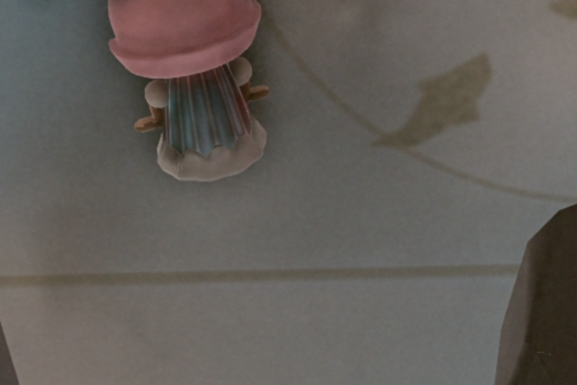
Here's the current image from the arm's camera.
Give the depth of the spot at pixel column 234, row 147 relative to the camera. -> Roughly 18.3 cm.
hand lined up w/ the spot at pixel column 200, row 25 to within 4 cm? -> yes
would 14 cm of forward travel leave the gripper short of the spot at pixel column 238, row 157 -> no
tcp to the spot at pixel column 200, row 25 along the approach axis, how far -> Estimated 7.4 cm.
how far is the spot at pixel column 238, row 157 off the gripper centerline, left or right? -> Approximately 0.8 cm left.
